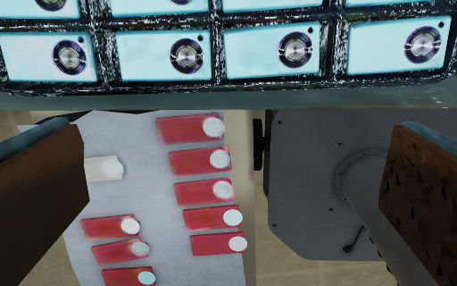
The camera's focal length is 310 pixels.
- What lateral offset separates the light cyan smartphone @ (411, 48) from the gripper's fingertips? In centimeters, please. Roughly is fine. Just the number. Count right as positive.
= 19
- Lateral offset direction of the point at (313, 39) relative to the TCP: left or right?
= right
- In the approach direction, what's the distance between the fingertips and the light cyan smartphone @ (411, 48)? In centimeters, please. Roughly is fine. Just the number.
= 28
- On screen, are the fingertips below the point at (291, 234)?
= no
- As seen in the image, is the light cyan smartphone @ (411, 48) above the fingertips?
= yes
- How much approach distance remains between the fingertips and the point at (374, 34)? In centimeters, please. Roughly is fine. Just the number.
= 28
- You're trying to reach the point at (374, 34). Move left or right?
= right
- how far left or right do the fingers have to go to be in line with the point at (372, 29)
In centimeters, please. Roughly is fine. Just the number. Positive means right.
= 15
